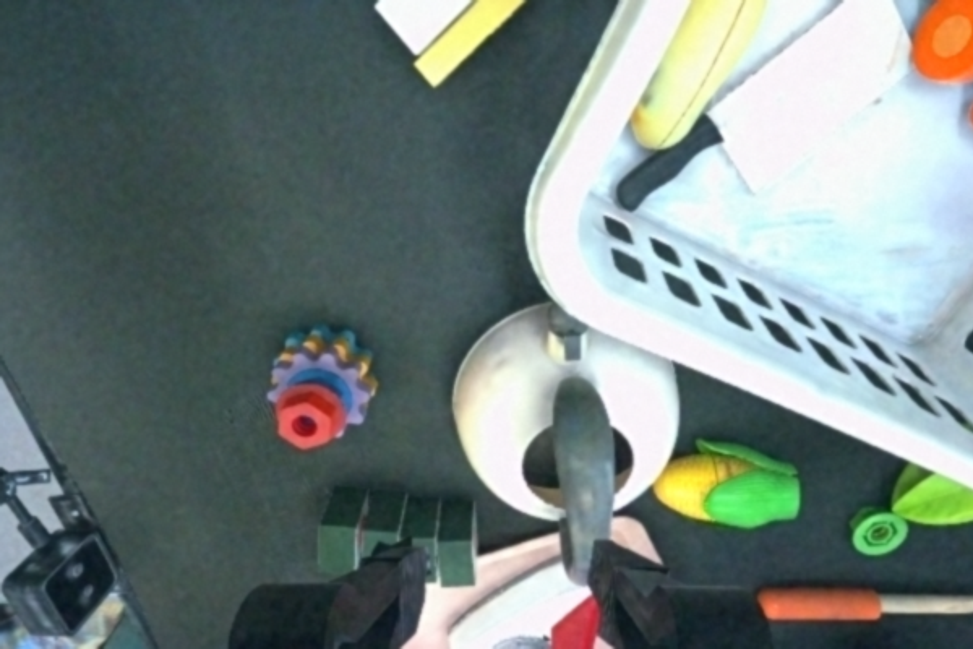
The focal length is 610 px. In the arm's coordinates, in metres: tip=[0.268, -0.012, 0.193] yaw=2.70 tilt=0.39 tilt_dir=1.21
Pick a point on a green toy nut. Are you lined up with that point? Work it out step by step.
Green toy nut: pixel (886, 534)
Spot straight below the gripper: (504, 400)
Error right in the picture ≈ 0.245 m
Error up in the picture ≈ -0.133 m
Picture right, in the arm's axes = (cos(yaw), sin(yaw)) = (cos(2.70), sin(2.70)) = (-0.904, 0.427)
Picture up, in the arm's axes = (-sin(yaw), cos(yaw)) = (-0.427, -0.904)
Move = error right · picture right + error up · picture up = 0.245 · (-0.904, 0.427) + (-0.133) · (-0.427, -0.904) = (-0.165, 0.225) m
Target = tip + move = (0.268, -0.012) + (-0.165, 0.225) = (0.103, 0.213) m
Length of the move = √((-0.165)² + 0.225²) = 0.279 m
Lined up (within 0.02 m)? 0.279 ≥ 0.02, so no
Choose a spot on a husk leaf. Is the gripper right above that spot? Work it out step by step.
Husk leaf: pixel (761, 459)
Spot straight below the gripper: (504, 400)
Error right in the picture ≈ 0.146 m
Error up in the picture ≈ -0.060 m
Picture right, in the arm's axes = (cos(yaw), sin(yaw)) = (cos(2.70), sin(2.70)) = (-0.904, 0.427)
Picture up, in the arm's axes = (-sin(yaw), cos(yaw)) = (-0.427, -0.904)
Move = error right · picture right + error up · picture up = 0.146 · (-0.904, 0.427) + (-0.060) · (-0.427, -0.904) = (-0.106, 0.117) m
Target = tip + move = (0.268, -0.012) + (-0.106, 0.117) = (0.162, 0.105) m
Length of the move = √((-0.106)² + 0.117²) = 0.158 m
Lined up (within 0.02 m)? 0.158 ≥ 0.02, so no
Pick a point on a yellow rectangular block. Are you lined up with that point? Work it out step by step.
Yellow rectangular block: pixel (464, 30)
Spot straight below the gripper: (504, 400)
Error right in the picture ≈ -0.015 m
Error up in the picture ≈ 0.160 m
Picture right, in the arm's axes = (cos(yaw), sin(yaw)) = (cos(2.70), sin(2.70)) = (-0.904, 0.427)
Picture up, in the arm's axes = (-sin(yaw), cos(yaw)) = (-0.427, -0.904)
Move = error right · picture right + error up · picture up = -0.015 · (-0.904, 0.427) + 0.160 · (-0.427, -0.904) = (-0.055, -0.151) m
Target = tip + move = (0.268, -0.012) + (-0.055, -0.151) = (0.213, -0.163) m
Length of the move = √((-0.055)² + (-0.151)²) = 0.161 m
Lined up (within 0.02 m)? 0.161 ≥ 0.02, so no
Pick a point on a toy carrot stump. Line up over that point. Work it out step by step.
Toy carrot stump: pixel (941, 46)
Spot straight below the gripper: (504, 400)
Error right in the picture ≈ 0.190 m
Error up in the picture ≈ 0.154 m
Picture right, in the arm's axes = (cos(yaw), sin(yaw)) = (cos(2.70), sin(2.70)) = (-0.904, 0.427)
Picture up, in the arm's axes = (-sin(yaw), cos(yaw)) = (-0.427, -0.904)
Move = error right · picture right + error up · picture up = 0.190 · (-0.904, 0.427) + 0.154 · (-0.427, -0.904) = (-0.238, -0.058) m
Target = tip + move = (0.268, -0.012) + (-0.238, -0.058) = (0.030, -0.070) m
Length of the move = √((-0.238)² + (-0.058)²) = 0.245 m
Already lined up (within 0.02 m)? 0.245 ≥ 0.02, so no
